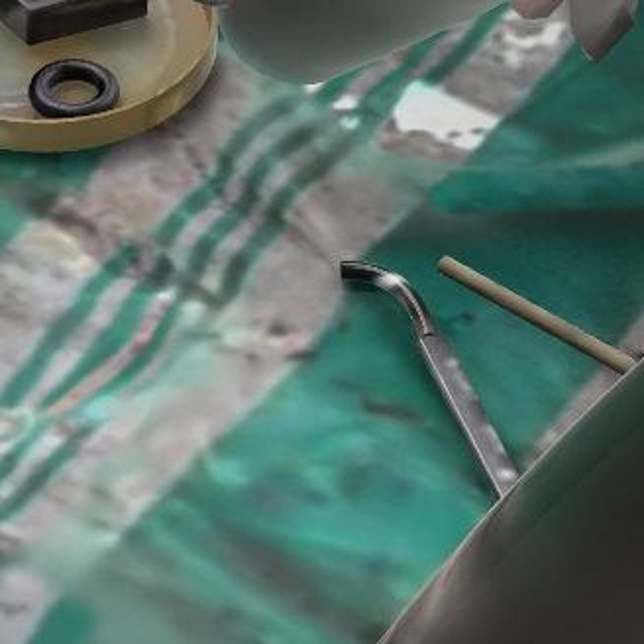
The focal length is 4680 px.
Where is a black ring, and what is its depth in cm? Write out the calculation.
Location: (44, 79)
Endpoints: (27, 93), (117, 83)
Span in the image = sqrt((117 - 27)**2 + (93 - 83)**2) = 91 px
Actual span ~ 2.8 cm
Depth = focal length * actual span / span in the image = 4680 * 2.8 / 91 = 144.0 cm
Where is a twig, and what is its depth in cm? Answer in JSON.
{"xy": [476, 281], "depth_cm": 139.9}
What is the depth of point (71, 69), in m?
1.464
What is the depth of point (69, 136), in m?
1.441
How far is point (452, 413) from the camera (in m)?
1.362
